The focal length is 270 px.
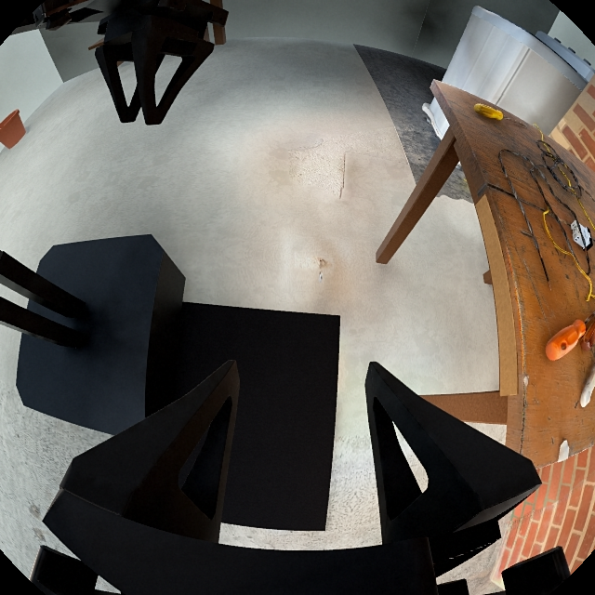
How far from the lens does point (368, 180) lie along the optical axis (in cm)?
116.5

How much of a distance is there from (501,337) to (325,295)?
74.7 cm

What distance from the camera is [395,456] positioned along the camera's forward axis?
8.2 cm

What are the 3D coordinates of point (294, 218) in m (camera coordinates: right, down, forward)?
(-0.013, -0.326, 1.070)

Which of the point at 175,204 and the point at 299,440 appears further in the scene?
the point at 175,204

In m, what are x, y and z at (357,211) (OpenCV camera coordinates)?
(0.259, -0.371, 1.099)

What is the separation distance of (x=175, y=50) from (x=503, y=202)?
15.32 inches

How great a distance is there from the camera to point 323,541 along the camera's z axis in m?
0.669

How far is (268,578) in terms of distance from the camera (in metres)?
0.023

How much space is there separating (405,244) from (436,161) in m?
0.553

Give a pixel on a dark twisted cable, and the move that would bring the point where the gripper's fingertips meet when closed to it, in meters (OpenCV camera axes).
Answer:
(580, 187), offset (0.621, -0.274, 0.206)

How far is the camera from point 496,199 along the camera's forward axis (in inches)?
10.39

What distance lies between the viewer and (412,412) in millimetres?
63

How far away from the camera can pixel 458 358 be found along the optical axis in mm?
909

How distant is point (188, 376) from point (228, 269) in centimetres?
42.0

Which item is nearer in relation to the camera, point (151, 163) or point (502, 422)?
point (502, 422)

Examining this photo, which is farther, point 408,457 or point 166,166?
point 166,166

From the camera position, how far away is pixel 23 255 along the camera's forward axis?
964 mm
